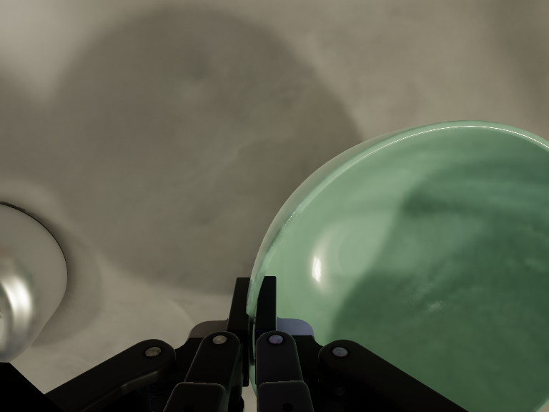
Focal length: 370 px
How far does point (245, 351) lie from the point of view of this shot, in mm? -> 120 millimeters.
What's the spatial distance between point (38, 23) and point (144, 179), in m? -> 0.089 meters.
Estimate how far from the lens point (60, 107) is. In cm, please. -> 19.2 centimeters.
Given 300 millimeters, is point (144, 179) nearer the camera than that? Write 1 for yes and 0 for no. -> 1
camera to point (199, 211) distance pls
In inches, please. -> 8.6 inches.
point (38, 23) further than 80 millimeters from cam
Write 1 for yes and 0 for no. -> 1
